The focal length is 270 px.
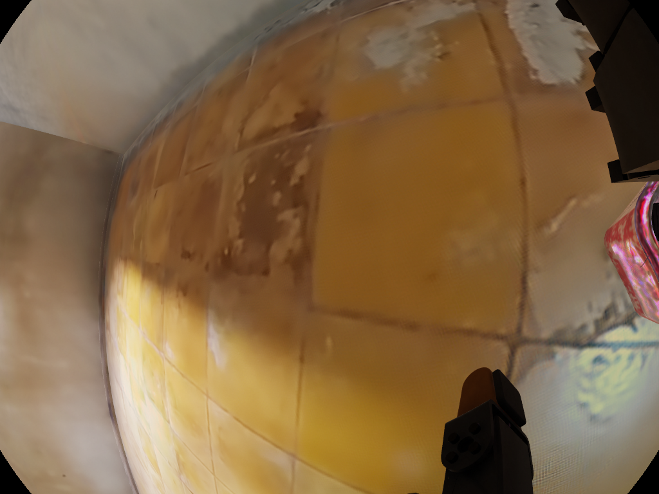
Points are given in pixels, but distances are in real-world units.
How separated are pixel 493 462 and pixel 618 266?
0.178m

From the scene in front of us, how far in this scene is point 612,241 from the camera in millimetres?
107

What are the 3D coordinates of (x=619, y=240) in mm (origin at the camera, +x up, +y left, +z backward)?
(4, -181, -95)

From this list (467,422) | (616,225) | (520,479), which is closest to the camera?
(520,479)

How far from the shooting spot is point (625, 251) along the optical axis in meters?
0.091

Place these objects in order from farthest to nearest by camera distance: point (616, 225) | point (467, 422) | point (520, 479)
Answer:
point (616, 225) > point (467, 422) > point (520, 479)

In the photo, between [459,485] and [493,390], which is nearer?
[459,485]

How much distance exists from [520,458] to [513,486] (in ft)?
0.056

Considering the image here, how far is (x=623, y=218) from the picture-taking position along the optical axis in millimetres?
92

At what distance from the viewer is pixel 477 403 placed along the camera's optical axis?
79 millimetres

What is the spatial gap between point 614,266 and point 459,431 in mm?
180

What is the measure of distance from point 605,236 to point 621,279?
3.6 cm

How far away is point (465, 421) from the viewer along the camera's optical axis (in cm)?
6.9

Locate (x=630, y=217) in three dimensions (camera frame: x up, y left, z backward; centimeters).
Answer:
(1.7, -17.0, -8.0)

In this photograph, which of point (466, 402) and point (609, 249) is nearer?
point (466, 402)

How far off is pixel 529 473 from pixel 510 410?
0.027 meters

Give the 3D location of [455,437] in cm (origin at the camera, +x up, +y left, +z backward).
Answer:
(-6.2, -4.1, -6.4)

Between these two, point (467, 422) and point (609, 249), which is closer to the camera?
point (467, 422)

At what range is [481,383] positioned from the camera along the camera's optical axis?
0.288 ft

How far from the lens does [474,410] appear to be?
0.071 metres

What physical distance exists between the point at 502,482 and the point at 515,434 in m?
0.030

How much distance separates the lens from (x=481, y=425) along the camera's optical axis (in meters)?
0.062

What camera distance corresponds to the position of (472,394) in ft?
0.282
